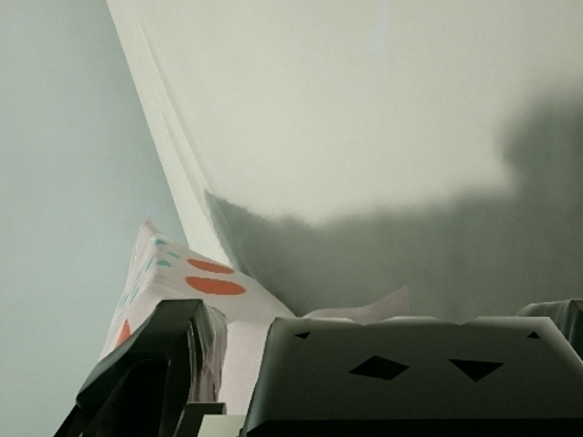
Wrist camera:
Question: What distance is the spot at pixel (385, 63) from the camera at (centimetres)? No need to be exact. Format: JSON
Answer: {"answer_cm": 26}

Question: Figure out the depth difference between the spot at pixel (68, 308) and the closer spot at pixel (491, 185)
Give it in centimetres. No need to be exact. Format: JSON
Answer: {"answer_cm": 99}

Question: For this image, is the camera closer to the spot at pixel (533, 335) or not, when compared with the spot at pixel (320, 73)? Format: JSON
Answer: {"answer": true}

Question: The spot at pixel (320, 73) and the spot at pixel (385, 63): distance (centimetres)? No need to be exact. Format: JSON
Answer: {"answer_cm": 7}

